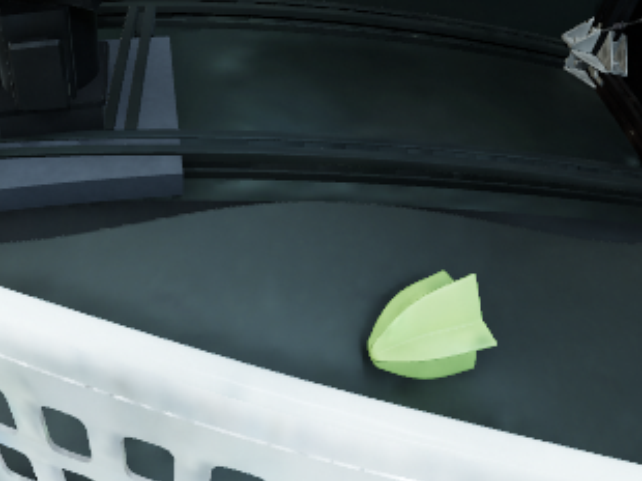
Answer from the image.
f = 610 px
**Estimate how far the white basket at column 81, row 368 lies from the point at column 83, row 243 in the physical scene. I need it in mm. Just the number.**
170

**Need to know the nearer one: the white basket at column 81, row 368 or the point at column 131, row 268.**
white basket at column 81, row 368

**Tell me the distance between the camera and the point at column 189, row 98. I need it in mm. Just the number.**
374

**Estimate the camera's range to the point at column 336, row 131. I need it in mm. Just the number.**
375

